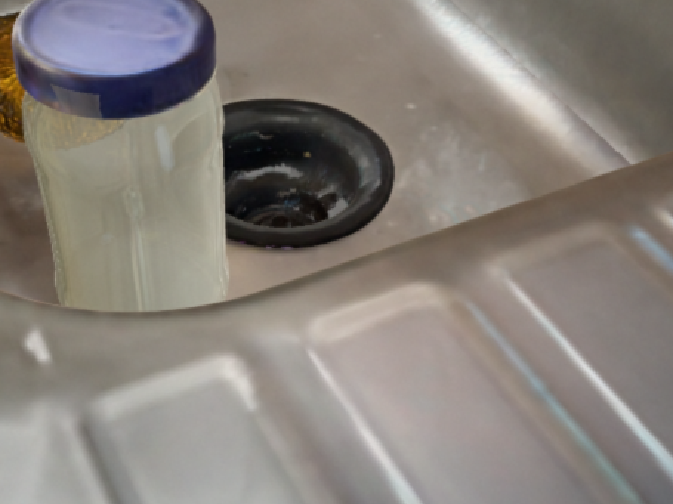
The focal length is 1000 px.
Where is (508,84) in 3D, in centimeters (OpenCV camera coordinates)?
(9.5, -9.3, 56.3)

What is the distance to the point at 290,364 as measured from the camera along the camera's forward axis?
229 mm

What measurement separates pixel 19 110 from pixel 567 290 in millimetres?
317

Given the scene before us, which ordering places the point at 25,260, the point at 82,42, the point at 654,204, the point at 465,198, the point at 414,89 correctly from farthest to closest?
the point at 414,89
the point at 465,198
the point at 25,260
the point at 82,42
the point at 654,204

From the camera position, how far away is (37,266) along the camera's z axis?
44.6 cm

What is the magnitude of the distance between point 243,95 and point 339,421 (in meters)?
0.360

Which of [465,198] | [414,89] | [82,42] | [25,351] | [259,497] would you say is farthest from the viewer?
[414,89]

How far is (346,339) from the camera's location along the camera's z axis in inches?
9.37

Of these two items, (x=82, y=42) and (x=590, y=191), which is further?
(x=82, y=42)

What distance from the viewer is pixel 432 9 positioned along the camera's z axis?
0.613 metres

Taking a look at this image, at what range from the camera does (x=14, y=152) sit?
500 millimetres

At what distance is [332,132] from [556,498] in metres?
0.351

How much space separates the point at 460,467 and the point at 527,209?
0.283ft

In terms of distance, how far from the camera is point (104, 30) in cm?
33.7

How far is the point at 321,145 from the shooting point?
543mm

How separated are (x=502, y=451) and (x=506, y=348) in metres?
0.029

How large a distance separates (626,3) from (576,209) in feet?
0.869

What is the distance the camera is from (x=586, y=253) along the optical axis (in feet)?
0.867

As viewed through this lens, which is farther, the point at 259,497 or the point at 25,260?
the point at 25,260

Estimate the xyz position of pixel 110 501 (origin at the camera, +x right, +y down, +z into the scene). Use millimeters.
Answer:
(-46, 51, 200)

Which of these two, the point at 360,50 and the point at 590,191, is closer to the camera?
the point at 590,191

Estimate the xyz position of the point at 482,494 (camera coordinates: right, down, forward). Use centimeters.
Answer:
(3.0, 5.0, 20.9)

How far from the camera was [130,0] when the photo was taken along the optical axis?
13.86 inches
